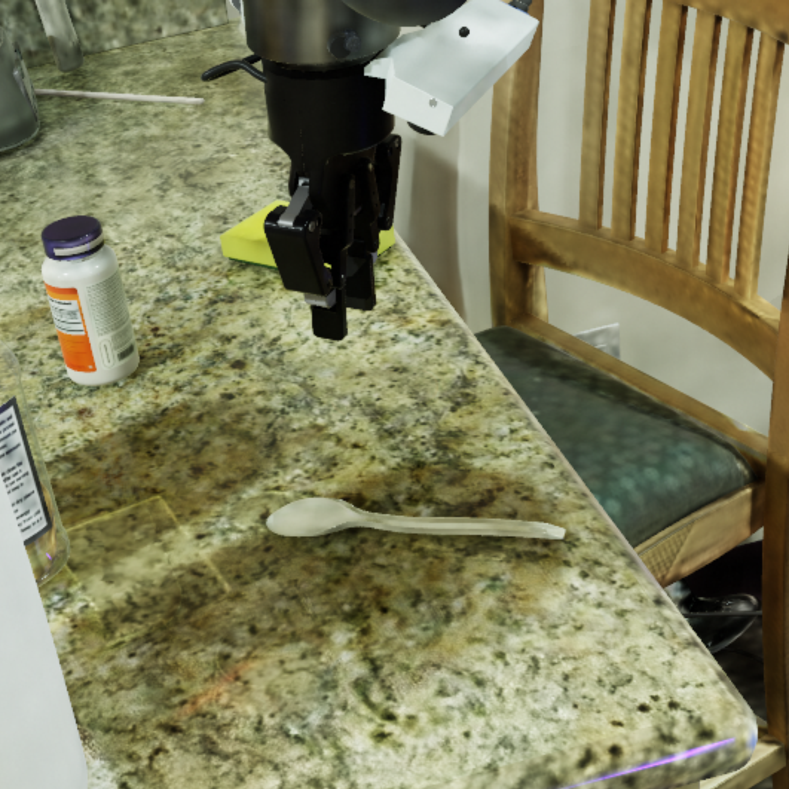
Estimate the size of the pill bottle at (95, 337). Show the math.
Actual size ≈ 8.9 cm
Edge pixels: (77, 258), (106, 384)
Size in pixels = √((106 - 77)² + (384 - 258)²) = 129 px
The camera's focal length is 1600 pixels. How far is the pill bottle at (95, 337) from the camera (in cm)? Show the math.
Distance = focal length × actual size / size in pixels = 1600 × 8.9 / 129 = 110.4 cm
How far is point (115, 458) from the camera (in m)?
1.00
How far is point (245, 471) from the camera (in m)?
0.97
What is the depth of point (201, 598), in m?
0.87
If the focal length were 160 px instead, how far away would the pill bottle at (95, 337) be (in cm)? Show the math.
Distance = focal length × actual size / size in pixels = 160 × 8.9 / 129 = 11.0 cm
